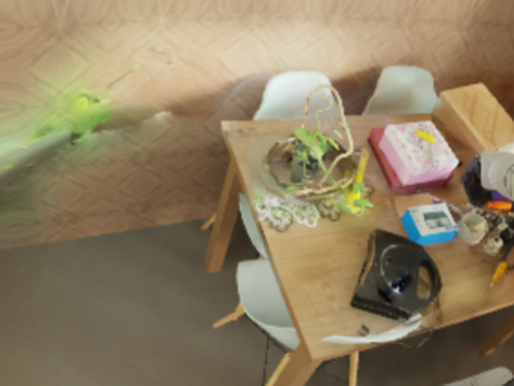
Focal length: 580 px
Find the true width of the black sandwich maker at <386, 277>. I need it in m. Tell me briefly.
My estimate is 0.22 metres.
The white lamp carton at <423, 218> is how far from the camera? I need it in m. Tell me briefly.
Maybe 1.66 metres.
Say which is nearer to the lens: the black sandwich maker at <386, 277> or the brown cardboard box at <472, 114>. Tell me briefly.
Going with the black sandwich maker.
